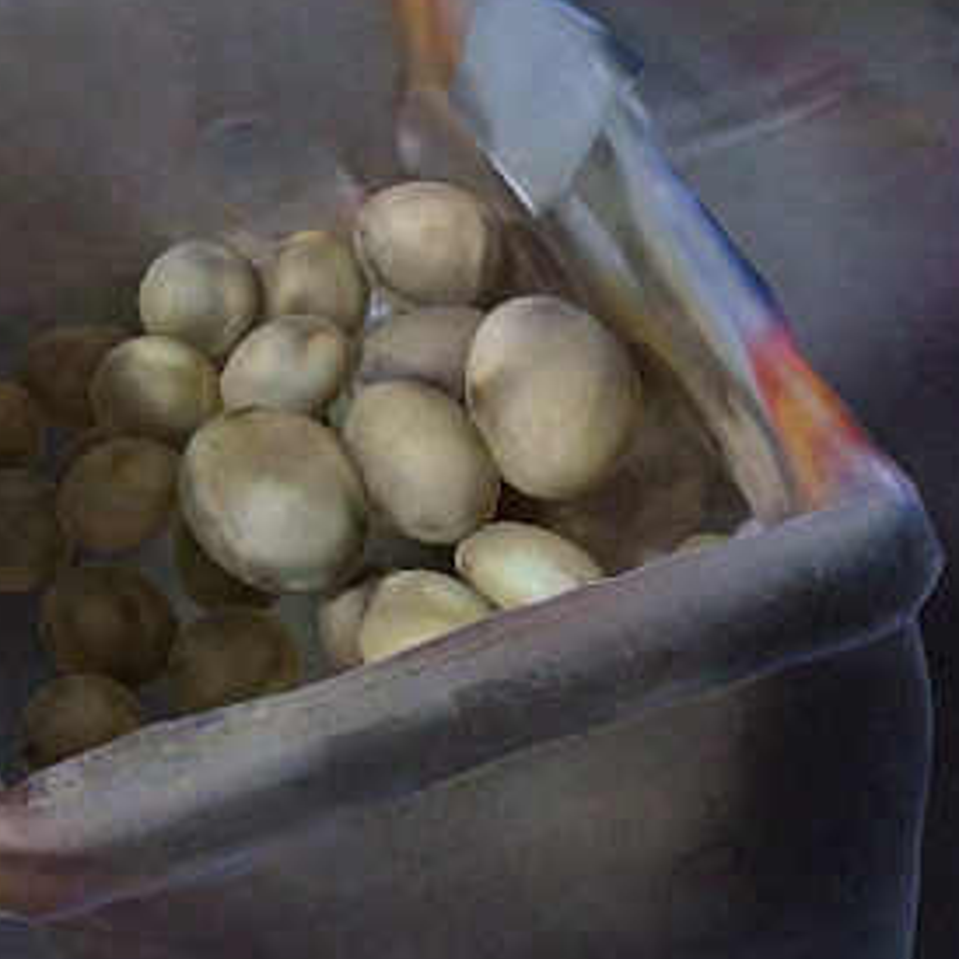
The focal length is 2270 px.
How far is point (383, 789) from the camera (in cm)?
44.7
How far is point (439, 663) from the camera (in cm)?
42.0
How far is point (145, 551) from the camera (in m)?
0.675
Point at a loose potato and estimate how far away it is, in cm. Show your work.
Location: (397, 442)
Edges: (386, 382), (461, 541)
Size in pixels = √((461 - 386)² + (541 - 382)²) = 176 px
Physical size ≈ 4.9 cm
Depth = focal length × physical size / size in pixels = 2270 × 4.9 / 176 = 63.2 cm
